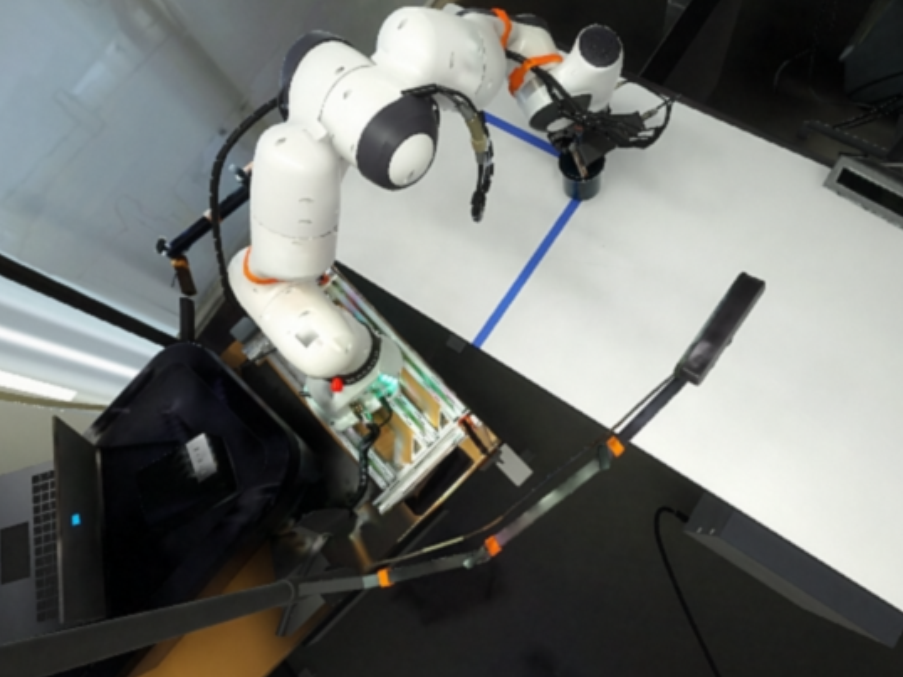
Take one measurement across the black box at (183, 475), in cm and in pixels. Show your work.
Physical size ≈ 12.4 cm
Edges: (170, 452), (204, 513)
Apparent size = √((204 − 170)² + (513 − 452)²) = 70 px
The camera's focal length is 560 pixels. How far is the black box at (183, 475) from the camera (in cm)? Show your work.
Distance from the camera = focal length × physical size ÷ apparent size = 560 × 12.4 ÷ 70 = 99.2 cm
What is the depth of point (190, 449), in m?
0.97
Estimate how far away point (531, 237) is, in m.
1.31
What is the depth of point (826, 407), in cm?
113.2
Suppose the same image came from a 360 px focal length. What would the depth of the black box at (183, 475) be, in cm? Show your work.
Distance from the camera = focal length × physical size ÷ apparent size = 360 × 12.4 ÷ 70 = 63.8 cm
